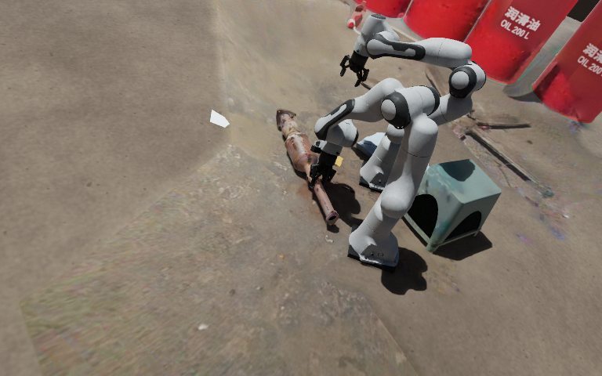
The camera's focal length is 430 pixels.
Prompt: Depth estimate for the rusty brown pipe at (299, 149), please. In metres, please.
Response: 1.99m

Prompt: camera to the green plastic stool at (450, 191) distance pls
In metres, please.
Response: 1.82m

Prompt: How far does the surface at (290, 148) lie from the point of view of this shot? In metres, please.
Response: 2.02m

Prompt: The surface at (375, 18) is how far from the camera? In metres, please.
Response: 1.85m

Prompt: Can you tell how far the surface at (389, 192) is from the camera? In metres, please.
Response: 1.51m

